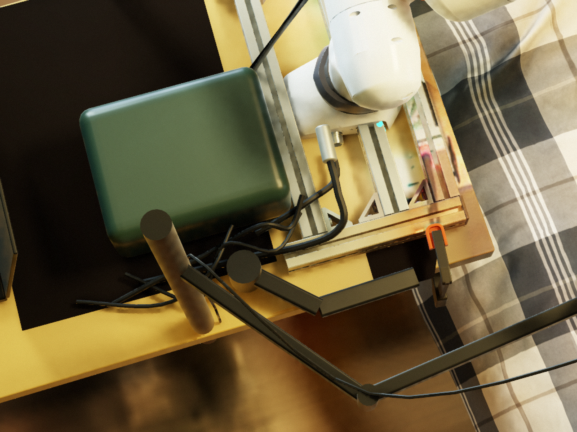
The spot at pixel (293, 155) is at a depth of 2.21 m.
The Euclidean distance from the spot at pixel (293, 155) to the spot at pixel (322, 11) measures 0.23 m.
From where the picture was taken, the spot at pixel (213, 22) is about 2.30 m away.
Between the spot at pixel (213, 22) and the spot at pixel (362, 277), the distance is 0.46 m.
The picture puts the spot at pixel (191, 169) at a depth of 2.11 m.
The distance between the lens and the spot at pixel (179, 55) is 2.28 m.
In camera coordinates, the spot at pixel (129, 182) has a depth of 2.11 m.
